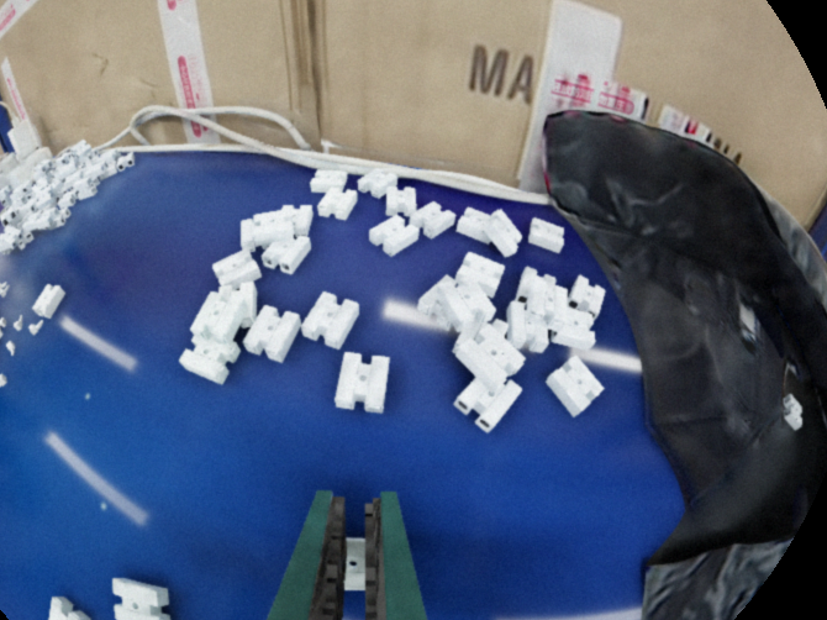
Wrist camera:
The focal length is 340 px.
fingertips to the white h-shaped block @ (352, 378) = 54 millimetres
